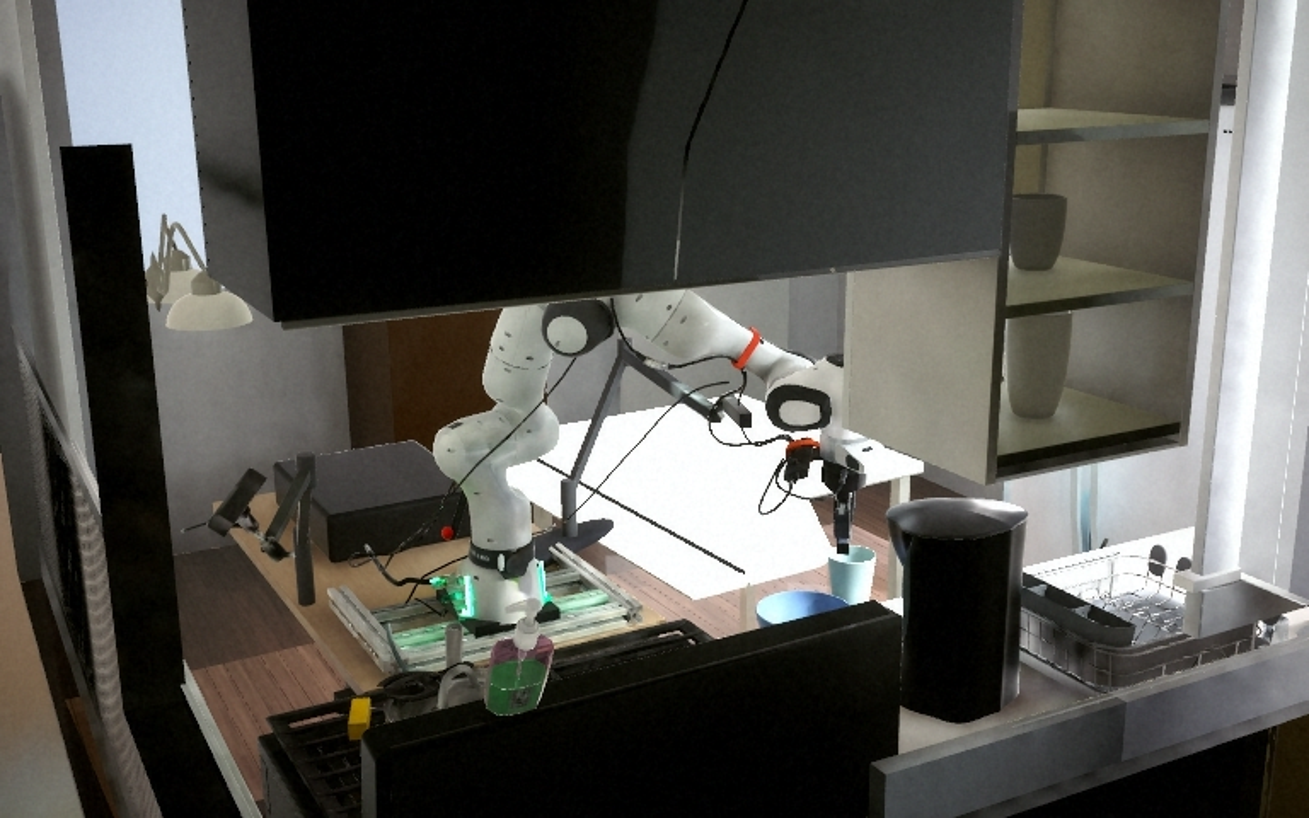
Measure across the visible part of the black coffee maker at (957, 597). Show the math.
Physical span ≈ 35.0 cm
Endpoints: (957, 499), (957, 724)
Apparent span = 724 - 499 = 225 px
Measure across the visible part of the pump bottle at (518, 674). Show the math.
Physical span ≈ 7.4 cm
Endpoints: (487, 668), (546, 680)
Apparent span = √((546 - 487)² + (680 - 668)²) = 60 px
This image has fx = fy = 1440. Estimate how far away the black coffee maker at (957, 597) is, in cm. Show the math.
Distance from the camera = focal length × physical span / apparent span = 1440 × 35.0 / 225 = 224.0 cm
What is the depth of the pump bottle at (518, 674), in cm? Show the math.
Distance from the camera = focal length × physical span / apparent span = 1440 × 7.4 / 60 = 177.6 cm
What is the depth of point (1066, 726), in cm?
205.5
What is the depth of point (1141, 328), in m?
2.089
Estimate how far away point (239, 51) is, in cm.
137.6
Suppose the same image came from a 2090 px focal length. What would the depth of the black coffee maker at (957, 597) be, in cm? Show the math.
Distance from the camera = focal length × physical span / apparent span = 2090 × 35.0 / 225 = 325.1 cm
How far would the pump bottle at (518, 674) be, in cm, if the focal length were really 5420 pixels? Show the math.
Distance from the camera = focal length × physical span / apparent span = 5420 × 7.4 / 60 = 668.5 cm
